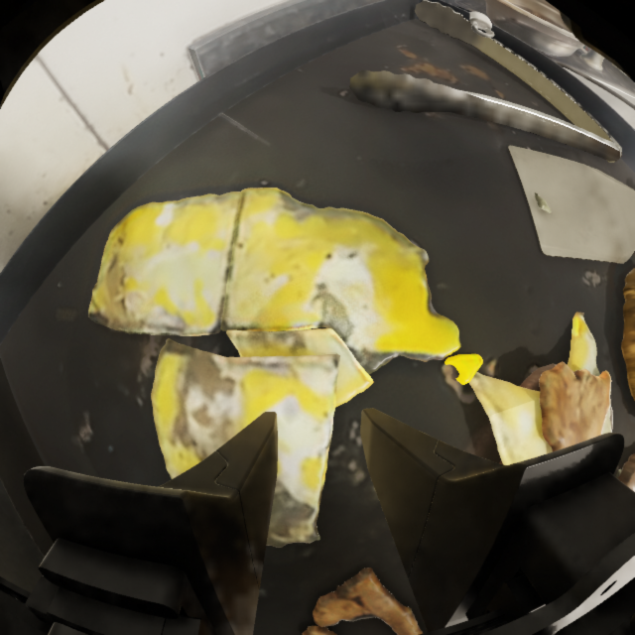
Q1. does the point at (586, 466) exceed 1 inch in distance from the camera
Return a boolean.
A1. true

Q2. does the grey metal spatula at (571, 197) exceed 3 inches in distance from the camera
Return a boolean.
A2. true

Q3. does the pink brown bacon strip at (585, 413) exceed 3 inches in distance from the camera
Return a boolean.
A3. true

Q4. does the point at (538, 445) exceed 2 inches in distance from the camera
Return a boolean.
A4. true

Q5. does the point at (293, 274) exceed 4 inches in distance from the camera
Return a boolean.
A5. true

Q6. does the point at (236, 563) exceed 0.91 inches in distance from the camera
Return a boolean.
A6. true

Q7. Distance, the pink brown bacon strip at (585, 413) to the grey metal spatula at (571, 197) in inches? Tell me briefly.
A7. roughly 7.1 inches

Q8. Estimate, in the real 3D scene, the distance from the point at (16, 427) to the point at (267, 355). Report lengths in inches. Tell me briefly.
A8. Just about 8.6 inches.

